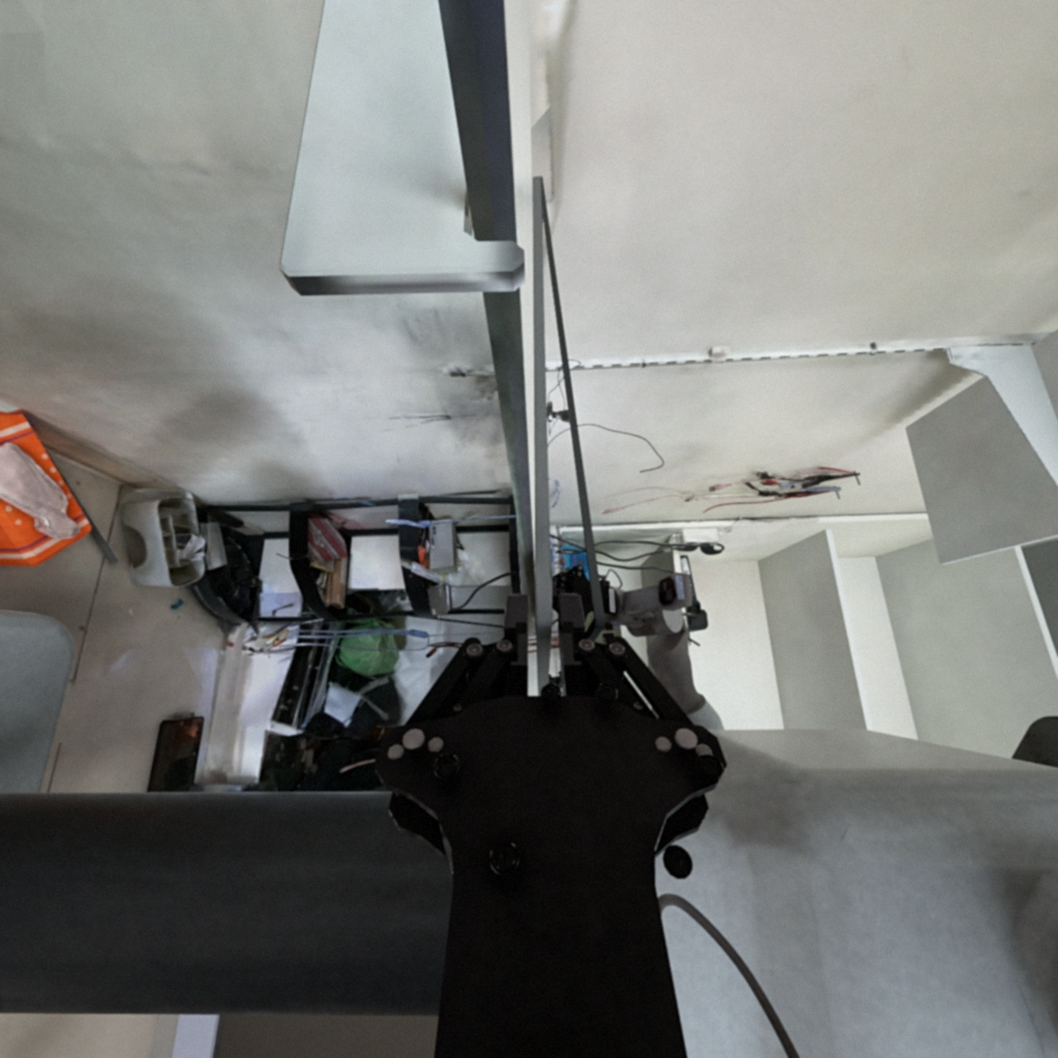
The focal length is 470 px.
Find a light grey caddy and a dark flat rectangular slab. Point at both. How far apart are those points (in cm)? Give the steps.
Light grey caddy: pixel (164, 565), depth ≈ 98.9 cm
Dark flat rectangular slab: pixel (176, 776), depth ≈ 106.7 cm
Difference across the image ≈ 49.0 cm
Depth difference = 106.7 − 98.9 = 7.8 cm
Straight-line distance = √(difference across the image² + depth difference²) = √(49.0² + 7.8²) = 49.6 cm
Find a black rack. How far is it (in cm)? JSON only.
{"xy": [312, 593], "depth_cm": 115.9}
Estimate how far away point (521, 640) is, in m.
0.16
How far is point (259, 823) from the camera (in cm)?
33.3
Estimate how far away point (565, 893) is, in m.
0.10
